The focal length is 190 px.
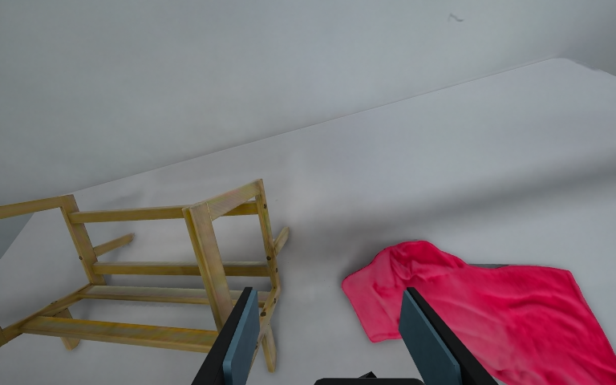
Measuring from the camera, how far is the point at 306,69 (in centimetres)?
43.5

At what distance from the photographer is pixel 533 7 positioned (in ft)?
1.346

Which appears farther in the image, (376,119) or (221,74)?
(376,119)

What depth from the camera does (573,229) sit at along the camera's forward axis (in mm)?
297

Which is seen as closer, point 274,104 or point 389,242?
point 389,242

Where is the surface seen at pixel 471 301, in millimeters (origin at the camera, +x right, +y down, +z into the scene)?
(223, 148, 257)

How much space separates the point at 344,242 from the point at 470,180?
0.279 metres

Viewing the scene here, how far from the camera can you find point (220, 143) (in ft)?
1.843

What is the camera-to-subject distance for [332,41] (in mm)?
399

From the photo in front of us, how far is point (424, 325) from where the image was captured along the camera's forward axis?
3.44 inches

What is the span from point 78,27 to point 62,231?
1.705 ft

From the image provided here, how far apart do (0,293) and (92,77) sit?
56.2 cm

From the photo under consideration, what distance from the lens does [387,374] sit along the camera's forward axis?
0.252m

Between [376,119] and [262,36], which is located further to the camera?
[376,119]

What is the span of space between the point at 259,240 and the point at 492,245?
409mm

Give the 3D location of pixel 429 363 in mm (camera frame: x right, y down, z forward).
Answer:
(54, 76, 84)

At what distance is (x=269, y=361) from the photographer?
267 millimetres

